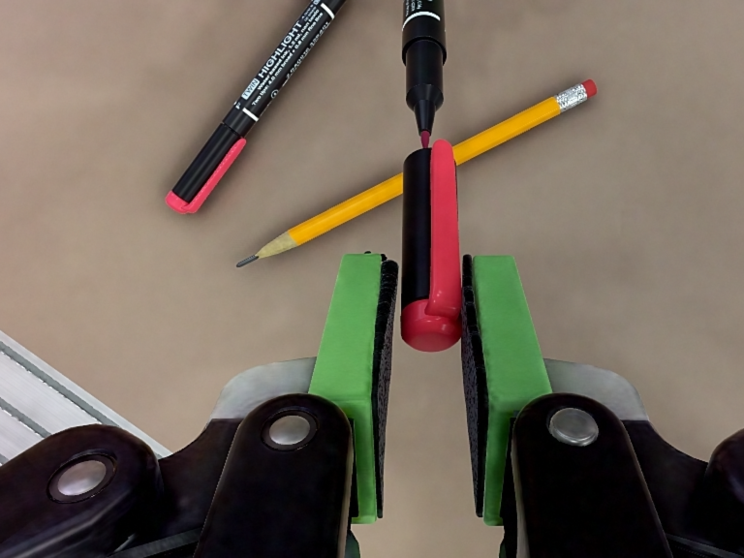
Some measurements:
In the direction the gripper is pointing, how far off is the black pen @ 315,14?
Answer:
6.3 inches.
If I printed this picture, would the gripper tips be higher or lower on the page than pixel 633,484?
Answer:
Higher.
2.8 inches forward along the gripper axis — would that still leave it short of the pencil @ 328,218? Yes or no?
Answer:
Yes.
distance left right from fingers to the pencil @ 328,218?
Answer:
Left 1.5 inches.
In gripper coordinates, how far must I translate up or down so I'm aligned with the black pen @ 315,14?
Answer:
Up 1.3 inches.
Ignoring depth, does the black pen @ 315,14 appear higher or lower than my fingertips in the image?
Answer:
Higher.
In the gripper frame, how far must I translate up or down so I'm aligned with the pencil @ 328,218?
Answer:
Down 1.5 inches.
